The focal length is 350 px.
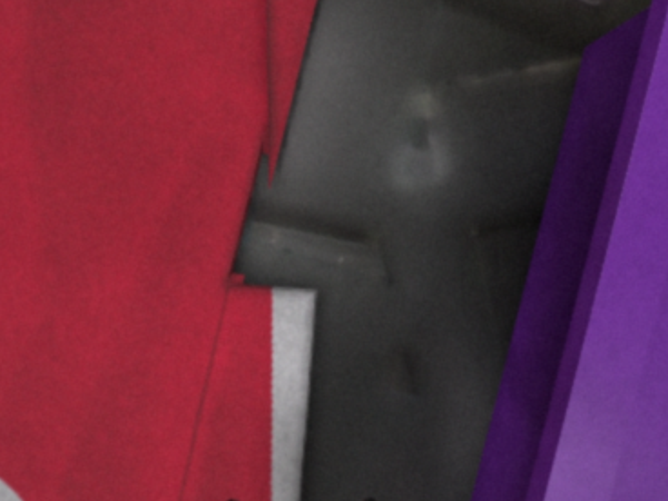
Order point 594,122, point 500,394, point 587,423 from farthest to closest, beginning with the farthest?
1. point 500,394
2. point 594,122
3. point 587,423

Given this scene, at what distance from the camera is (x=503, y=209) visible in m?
0.186

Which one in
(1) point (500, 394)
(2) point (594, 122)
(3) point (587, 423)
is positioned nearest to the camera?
(3) point (587, 423)

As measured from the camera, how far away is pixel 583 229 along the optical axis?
0.523 ft

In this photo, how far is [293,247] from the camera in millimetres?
179

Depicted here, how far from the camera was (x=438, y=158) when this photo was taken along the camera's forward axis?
181 mm

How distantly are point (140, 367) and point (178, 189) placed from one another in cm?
9.0

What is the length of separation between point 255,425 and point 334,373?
47mm

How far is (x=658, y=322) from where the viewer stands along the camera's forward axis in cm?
19.4

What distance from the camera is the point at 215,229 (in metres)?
0.170

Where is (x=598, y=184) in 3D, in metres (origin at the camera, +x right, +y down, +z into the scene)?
(0.110, -0.030, 0.156)

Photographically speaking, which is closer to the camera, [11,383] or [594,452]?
[594,452]

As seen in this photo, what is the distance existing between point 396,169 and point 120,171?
0.137 meters

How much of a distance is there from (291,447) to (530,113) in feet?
0.682

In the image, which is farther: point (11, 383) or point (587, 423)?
point (11, 383)

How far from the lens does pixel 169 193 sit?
0.166 metres

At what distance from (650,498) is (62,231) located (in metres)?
0.324

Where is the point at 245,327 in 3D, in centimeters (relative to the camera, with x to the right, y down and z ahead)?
(-4.6, 3.6, 17.6)

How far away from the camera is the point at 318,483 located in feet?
0.628

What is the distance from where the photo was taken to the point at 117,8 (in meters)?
0.156

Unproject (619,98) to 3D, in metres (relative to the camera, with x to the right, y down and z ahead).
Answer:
(0.119, -0.066, 0.154)

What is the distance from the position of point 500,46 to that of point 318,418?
212 mm
